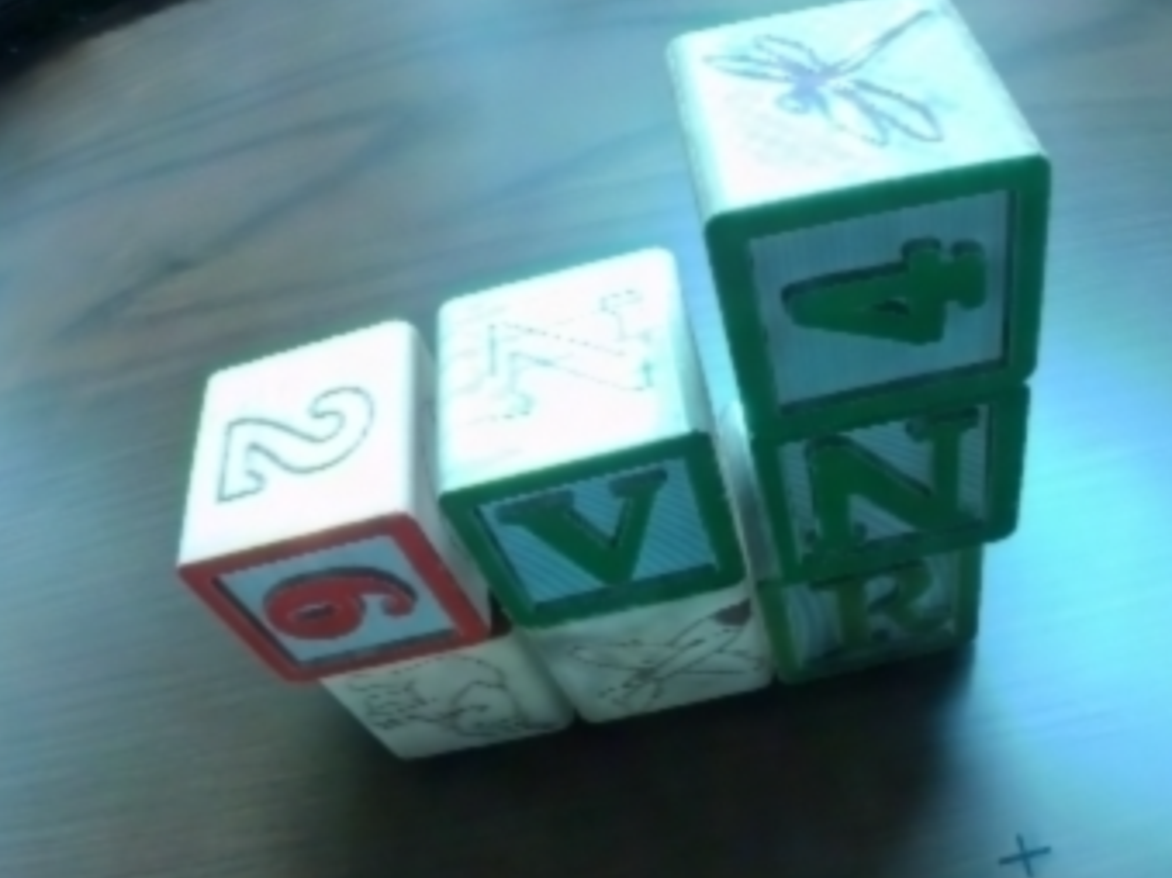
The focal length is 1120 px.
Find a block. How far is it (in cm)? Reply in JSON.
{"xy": [606, 496], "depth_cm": 12.1}
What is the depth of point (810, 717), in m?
0.160
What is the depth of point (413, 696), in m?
0.148
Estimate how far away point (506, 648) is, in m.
0.142
